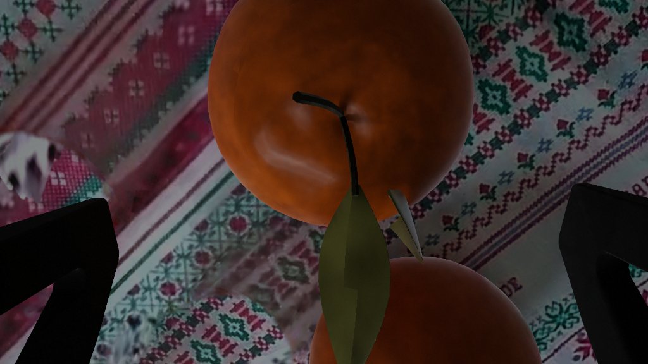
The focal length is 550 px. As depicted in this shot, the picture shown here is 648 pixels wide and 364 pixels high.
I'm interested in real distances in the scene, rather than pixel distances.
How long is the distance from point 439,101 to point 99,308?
0.088 meters

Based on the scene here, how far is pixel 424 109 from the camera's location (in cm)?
13.2

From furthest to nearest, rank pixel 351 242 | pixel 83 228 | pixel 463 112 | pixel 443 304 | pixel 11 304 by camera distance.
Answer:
pixel 443 304
pixel 463 112
pixel 351 242
pixel 83 228
pixel 11 304

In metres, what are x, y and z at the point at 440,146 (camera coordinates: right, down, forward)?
(0.029, -0.009, 0.139)

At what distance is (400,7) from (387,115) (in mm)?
27

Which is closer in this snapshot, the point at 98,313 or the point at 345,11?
the point at 98,313

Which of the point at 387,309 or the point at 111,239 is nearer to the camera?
the point at 111,239

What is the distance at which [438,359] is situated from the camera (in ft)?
0.513

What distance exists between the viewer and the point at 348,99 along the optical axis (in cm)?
12.8

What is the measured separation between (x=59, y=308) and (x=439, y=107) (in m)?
0.093

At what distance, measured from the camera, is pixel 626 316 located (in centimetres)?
9.0

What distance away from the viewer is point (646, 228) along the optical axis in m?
0.081

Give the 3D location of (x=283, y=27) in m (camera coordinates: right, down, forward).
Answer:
(-0.009, -0.036, 0.129)

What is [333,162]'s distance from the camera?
13.3cm

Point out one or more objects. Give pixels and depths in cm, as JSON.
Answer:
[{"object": "orange fruit", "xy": [369, 140], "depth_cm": 13.1}]

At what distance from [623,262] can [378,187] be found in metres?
0.058

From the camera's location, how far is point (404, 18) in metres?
0.131

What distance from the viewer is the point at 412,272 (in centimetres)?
18.3
